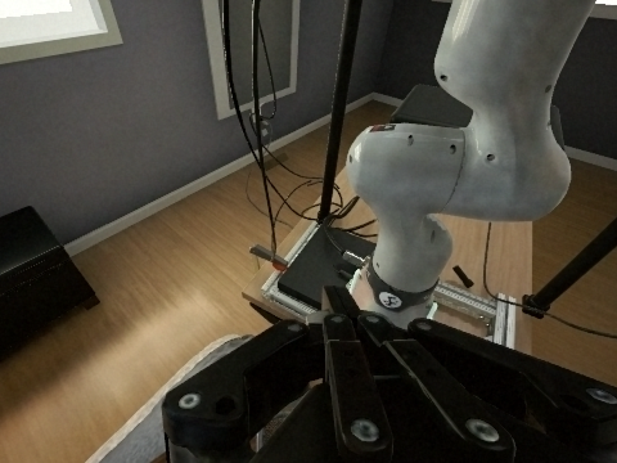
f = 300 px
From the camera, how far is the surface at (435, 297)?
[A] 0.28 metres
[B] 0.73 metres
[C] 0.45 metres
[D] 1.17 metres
B
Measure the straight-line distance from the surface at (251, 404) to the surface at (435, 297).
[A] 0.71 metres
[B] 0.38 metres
A
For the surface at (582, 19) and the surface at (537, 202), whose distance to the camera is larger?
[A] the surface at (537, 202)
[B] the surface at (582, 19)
A
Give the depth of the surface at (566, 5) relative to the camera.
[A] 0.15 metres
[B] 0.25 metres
B
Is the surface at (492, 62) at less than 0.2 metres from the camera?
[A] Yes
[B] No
B
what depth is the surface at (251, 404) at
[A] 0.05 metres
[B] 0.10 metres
B
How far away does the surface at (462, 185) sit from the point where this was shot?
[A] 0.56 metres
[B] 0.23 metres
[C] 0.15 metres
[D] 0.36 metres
D
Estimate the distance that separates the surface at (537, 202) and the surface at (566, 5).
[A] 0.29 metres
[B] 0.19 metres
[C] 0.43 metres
B
